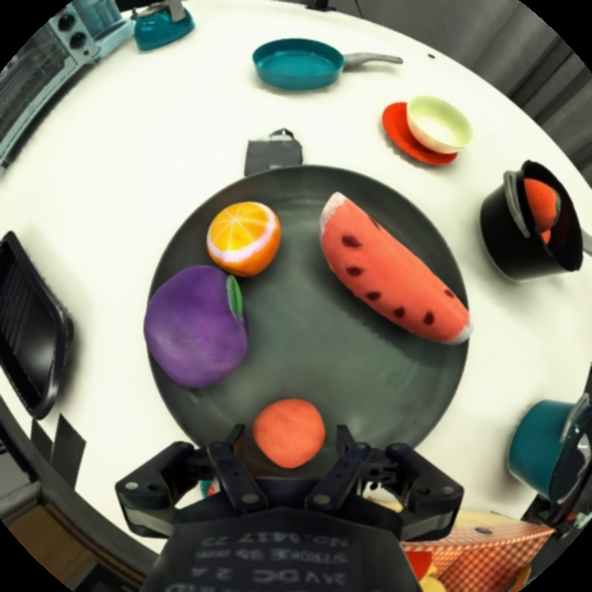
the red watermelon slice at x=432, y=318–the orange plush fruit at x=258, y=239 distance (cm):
12.7
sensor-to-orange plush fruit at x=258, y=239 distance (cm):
16.3
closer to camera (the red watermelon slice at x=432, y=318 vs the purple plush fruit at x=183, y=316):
purple plush fruit
